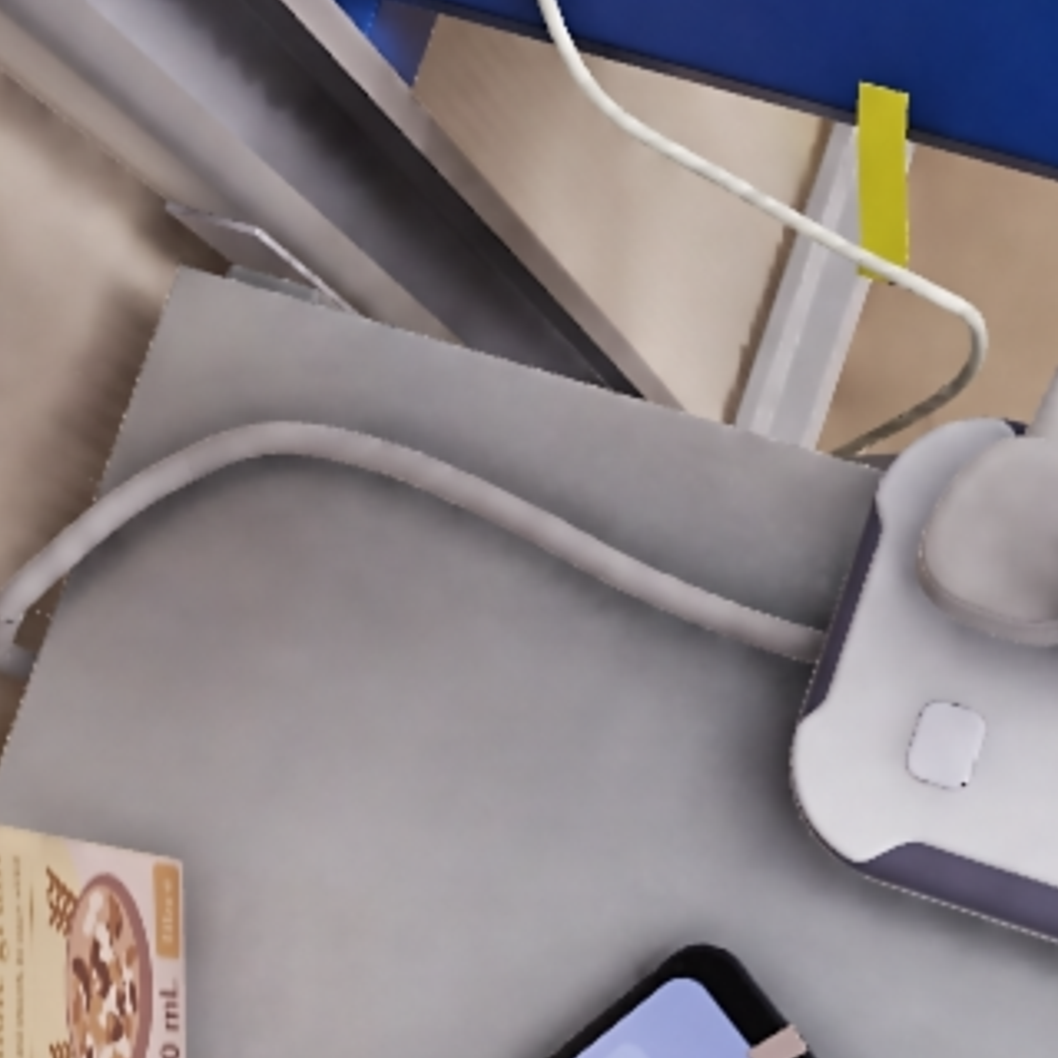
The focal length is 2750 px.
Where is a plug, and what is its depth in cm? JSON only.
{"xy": [1036, 558], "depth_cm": 51.2}
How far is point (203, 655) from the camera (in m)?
0.586
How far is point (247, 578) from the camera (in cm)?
58.7
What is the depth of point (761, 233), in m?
1.143
